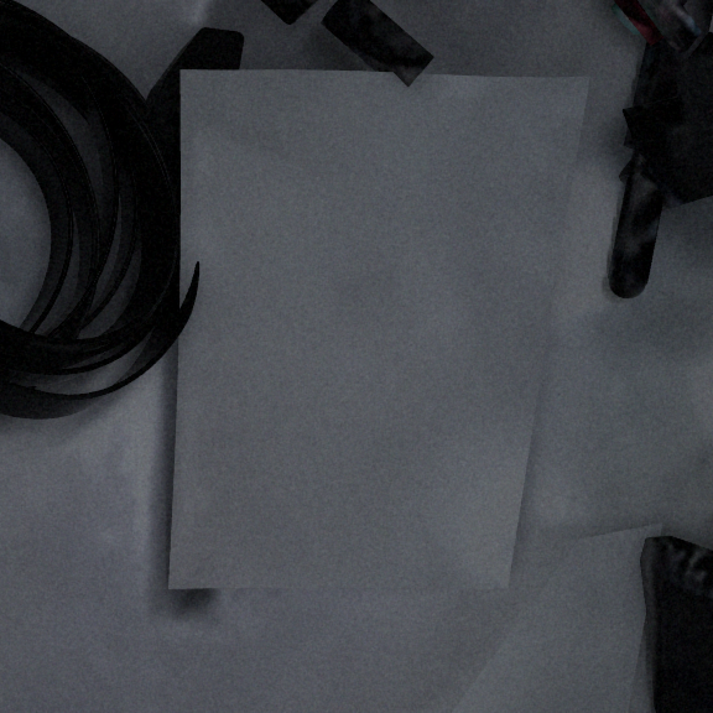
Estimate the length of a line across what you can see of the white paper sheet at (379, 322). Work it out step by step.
True size ≈ 26.5 cm
Opposite edges: (373, 587), (385, 72)
Size in pixels = sqrt((385 - 373)^2 + (587 - 72)^2) = 515 px
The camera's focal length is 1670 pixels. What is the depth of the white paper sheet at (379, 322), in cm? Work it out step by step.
Depth = focal length * true size / size in pixels = 1670 * 26.5 / 515 = 85.9 cm
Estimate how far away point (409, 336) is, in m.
0.864
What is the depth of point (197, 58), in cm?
84.0
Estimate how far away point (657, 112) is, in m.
0.872
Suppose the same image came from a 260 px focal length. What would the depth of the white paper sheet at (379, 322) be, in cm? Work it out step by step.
Depth = focal length * true size / size in pixels = 260 * 26.5 / 515 = 13.4 cm
